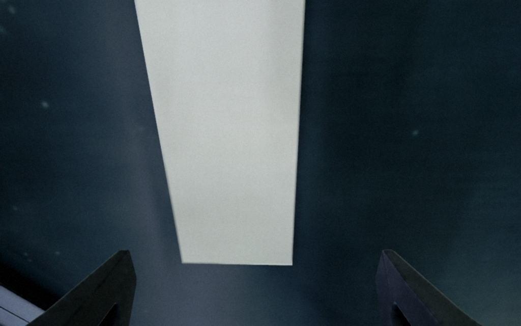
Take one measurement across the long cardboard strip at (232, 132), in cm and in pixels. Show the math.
Actual size: about 5.1 cm
Edge pixels: (158, 132), (298, 132)
Apparent size = 298 - 158 = 140 px
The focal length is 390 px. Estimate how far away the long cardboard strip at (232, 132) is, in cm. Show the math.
Distance from the camera = focal length * actual size / apparent size = 390 * 5.1 / 140 = 14.2 cm
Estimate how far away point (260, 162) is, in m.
0.150
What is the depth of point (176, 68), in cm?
12.9
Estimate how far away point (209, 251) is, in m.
0.178
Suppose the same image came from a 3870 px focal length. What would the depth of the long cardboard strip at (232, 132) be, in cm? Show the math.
Distance from the camera = focal length * actual size / apparent size = 3870 * 5.1 / 140 = 141.0 cm
